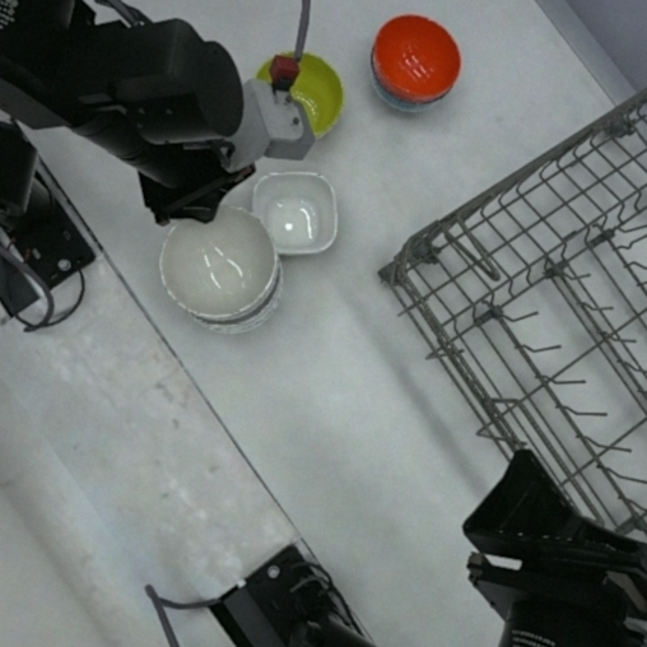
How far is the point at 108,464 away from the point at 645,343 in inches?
27.58

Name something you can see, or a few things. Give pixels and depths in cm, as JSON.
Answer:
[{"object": "grey dish rack", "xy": [611, 129], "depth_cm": 71.0}, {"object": "white round bowl", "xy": [214, 280], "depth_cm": 57.6}, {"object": "red bowl", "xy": [414, 41], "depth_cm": 69.1}, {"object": "white square bowl", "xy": [297, 195], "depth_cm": 66.8}]

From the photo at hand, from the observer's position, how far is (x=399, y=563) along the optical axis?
0.63 metres

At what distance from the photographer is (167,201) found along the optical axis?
0.44m

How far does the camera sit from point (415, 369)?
0.67 meters

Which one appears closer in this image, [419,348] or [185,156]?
[185,156]

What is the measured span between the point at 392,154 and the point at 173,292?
0.36 m

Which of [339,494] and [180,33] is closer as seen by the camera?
[180,33]

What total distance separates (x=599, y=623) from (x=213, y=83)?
36.0cm

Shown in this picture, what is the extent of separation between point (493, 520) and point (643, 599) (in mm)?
95

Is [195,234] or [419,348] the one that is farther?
[419,348]

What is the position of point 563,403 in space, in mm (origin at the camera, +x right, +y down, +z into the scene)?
(312, 104, 680)

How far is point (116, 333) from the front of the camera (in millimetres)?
626

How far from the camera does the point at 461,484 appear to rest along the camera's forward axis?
65.1 cm

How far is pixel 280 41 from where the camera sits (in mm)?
709

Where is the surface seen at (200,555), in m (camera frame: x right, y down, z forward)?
(-0.142, 0.268, 0.601)

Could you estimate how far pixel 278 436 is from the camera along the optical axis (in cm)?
63.5

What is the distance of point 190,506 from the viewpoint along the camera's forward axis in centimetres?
60.7
